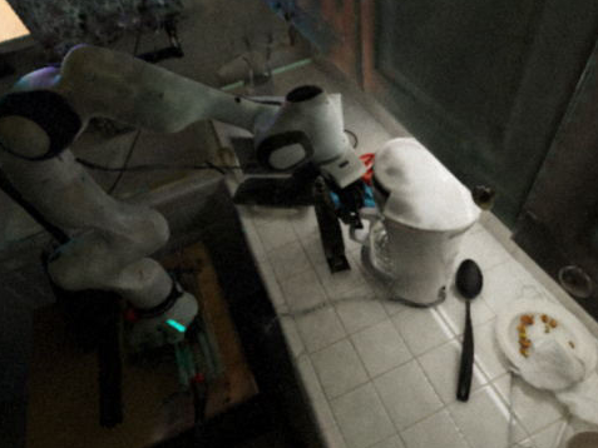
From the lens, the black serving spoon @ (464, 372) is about 2.5 ft away.
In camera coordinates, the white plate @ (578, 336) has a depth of 2.5 ft.
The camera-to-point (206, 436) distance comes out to 4.5 ft.
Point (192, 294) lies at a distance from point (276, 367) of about 2.7 ft.
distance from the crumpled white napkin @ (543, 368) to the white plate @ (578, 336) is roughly 0.4 ft
